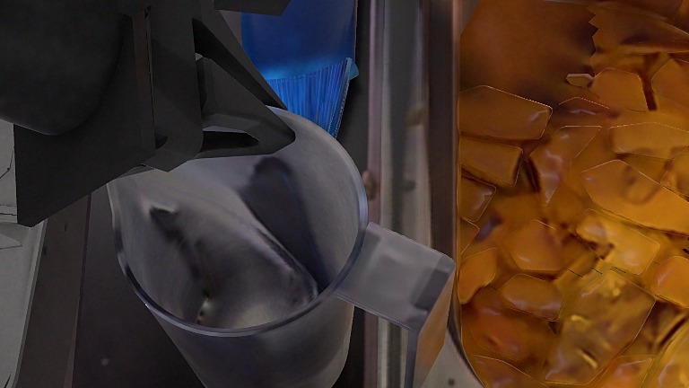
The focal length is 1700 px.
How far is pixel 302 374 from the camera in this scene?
686 millimetres

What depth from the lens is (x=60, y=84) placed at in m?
0.552

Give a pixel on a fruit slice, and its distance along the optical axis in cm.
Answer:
[632,202], 86.8 cm

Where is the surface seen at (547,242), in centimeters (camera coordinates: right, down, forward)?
(10.6, 2.5, 88.6)

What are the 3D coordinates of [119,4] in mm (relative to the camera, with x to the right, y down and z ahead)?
(-72, -61, 545)

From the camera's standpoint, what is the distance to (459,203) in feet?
2.957

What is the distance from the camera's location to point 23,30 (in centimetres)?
53.6

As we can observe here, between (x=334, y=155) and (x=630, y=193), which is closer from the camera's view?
(x=334, y=155)

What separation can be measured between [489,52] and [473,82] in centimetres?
2.4

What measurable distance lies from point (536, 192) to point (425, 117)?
0.328 feet

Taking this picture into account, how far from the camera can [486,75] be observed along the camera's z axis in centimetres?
93.4

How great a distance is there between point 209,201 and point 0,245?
30.95 inches

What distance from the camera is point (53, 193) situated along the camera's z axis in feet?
1.870

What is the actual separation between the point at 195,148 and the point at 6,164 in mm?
944

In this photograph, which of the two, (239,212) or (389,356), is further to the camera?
(389,356)

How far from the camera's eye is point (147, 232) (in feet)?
2.199

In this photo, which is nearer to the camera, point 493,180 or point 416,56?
point 416,56

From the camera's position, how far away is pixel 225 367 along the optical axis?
656mm
